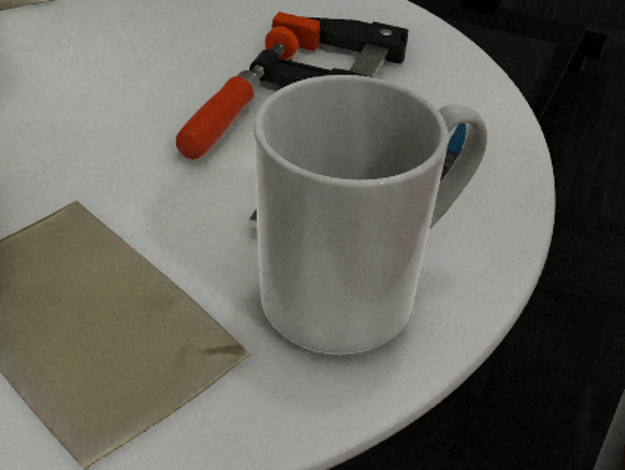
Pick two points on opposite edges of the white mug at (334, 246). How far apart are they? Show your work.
Real size: about 14.3 cm
Opposite edges: (303, 346), (386, 80)
Size in the image = sqrt((386 - 303)^2 + (346 - 80)^2) = 279 px
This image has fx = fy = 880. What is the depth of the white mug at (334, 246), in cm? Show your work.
Depth = focal length * real size / size in the image = 880 * 14.3 / 279 = 45.1 cm
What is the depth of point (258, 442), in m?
0.425
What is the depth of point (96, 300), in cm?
49.5
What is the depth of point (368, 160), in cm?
47.2
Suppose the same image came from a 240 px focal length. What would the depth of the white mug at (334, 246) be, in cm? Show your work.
Depth = focal length * real size / size in the image = 240 * 14.3 / 279 = 12.3 cm
